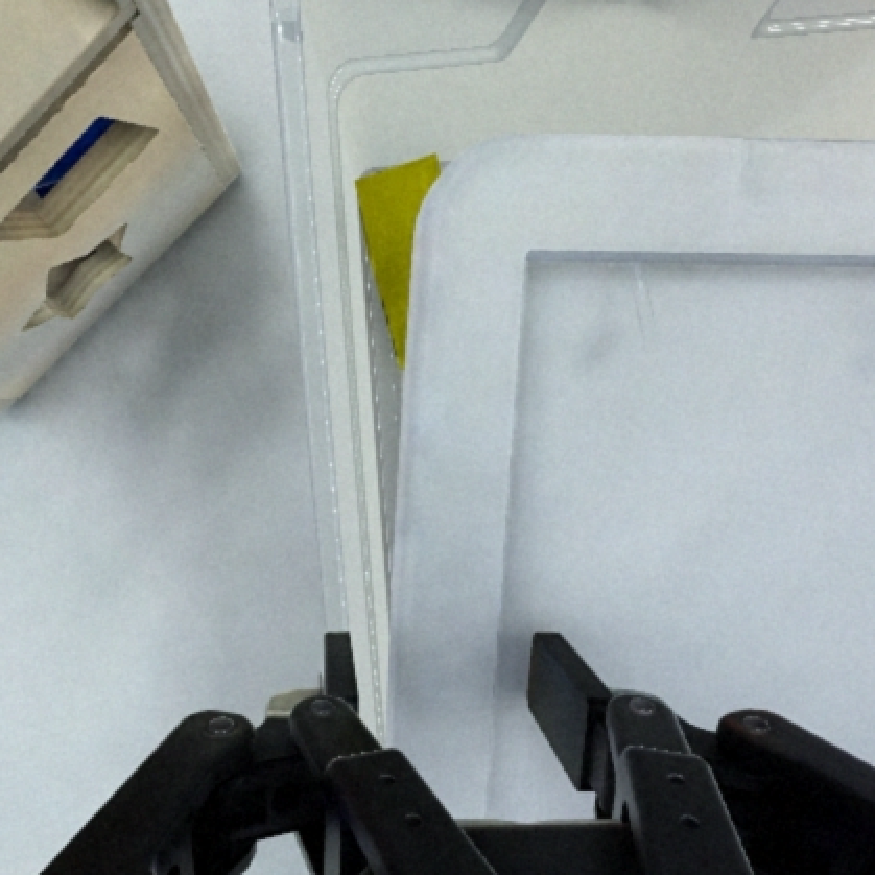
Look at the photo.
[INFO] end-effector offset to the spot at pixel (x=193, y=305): left by 82 mm, up by 96 mm and forward by 127 mm
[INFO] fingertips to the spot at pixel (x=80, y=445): 187 mm
